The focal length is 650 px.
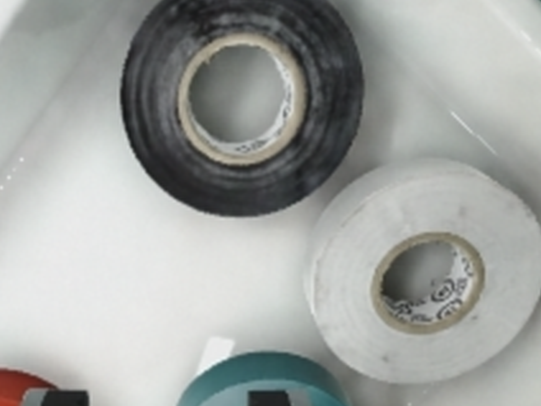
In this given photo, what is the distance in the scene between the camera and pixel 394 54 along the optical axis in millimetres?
216

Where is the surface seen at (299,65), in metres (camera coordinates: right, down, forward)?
(0.007, -0.038, 0.194)

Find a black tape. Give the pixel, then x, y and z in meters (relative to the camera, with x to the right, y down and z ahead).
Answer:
(330, 85), at (0.016, -0.033, 0.197)

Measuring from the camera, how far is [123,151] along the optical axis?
0.214 m

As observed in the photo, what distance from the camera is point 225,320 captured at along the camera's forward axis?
235 mm

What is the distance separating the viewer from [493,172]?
23.1 centimetres

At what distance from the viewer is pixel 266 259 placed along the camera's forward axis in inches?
9.05

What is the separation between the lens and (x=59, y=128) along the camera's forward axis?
0.689 ft

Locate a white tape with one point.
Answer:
(493, 310)

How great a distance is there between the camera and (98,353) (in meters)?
0.234

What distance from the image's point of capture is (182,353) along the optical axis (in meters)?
0.237
